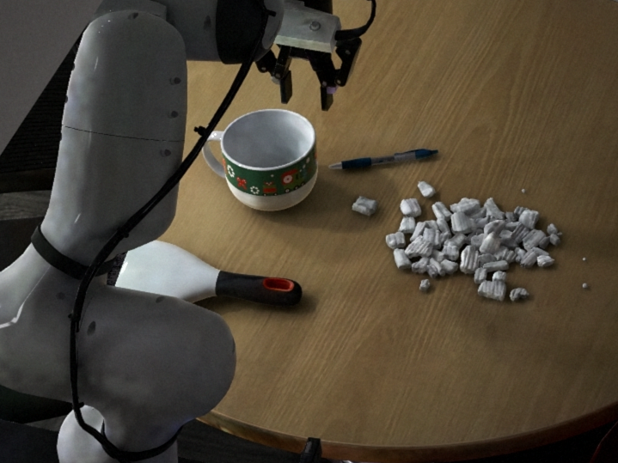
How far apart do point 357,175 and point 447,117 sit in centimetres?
16.2

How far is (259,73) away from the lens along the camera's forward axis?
9.838 ft

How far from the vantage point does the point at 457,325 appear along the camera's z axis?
2.610 m

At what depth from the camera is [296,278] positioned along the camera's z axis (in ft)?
8.828

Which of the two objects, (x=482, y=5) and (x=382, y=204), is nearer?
(x=382, y=204)

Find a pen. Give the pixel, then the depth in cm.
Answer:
[374, 160], 283.0 cm

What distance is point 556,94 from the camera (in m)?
2.918

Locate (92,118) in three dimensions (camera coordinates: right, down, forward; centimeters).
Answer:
(-18.9, -9.8, 191.4)

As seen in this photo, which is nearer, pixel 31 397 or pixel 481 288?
pixel 481 288

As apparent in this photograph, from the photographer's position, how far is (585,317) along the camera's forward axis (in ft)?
8.544

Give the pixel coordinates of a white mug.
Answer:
(249,146)

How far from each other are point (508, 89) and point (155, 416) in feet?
3.678

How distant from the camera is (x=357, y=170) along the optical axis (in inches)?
111.53

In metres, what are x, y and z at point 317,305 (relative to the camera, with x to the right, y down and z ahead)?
(0.010, 0.089, 2.653)

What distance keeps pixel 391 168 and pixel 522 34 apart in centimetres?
32.6

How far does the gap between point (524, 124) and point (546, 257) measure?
26.7cm

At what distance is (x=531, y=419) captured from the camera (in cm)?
249.0

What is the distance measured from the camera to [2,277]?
1975 mm

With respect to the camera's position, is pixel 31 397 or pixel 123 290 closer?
pixel 123 290
